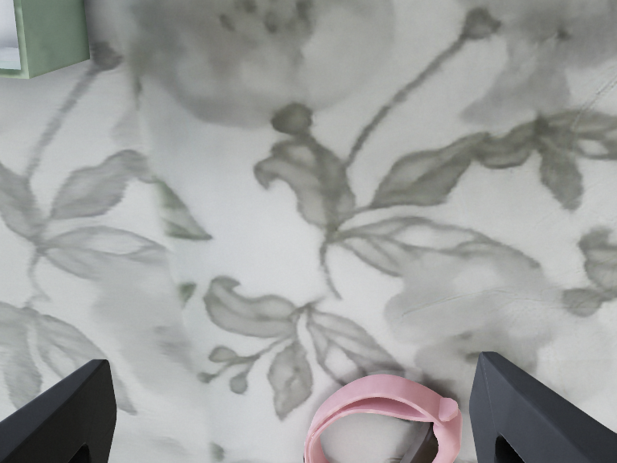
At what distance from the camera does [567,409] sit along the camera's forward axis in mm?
84

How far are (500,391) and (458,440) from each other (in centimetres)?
12.1

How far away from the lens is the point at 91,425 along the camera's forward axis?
101mm

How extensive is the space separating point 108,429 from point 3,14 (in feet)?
0.463

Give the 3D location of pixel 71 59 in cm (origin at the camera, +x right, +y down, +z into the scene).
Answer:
(-7.2, -5.2, 18.5)

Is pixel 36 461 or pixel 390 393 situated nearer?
pixel 36 461

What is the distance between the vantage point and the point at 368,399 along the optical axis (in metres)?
0.221

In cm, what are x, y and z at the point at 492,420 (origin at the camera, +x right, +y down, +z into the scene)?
(3.1, 3.2, 10.2)

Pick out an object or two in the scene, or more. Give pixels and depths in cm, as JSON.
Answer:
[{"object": "pink band watch", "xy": [383, 396], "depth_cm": 21.2}]

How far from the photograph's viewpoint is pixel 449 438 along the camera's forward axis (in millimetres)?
207

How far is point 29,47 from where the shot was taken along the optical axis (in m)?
0.163

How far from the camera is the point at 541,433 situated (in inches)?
3.27

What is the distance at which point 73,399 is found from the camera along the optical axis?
0.302 ft

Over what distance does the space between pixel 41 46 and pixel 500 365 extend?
145 mm

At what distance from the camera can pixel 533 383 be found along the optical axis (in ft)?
0.308

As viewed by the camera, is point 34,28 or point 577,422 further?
point 34,28

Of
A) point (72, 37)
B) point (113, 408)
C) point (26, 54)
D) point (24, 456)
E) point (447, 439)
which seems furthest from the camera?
point (447, 439)
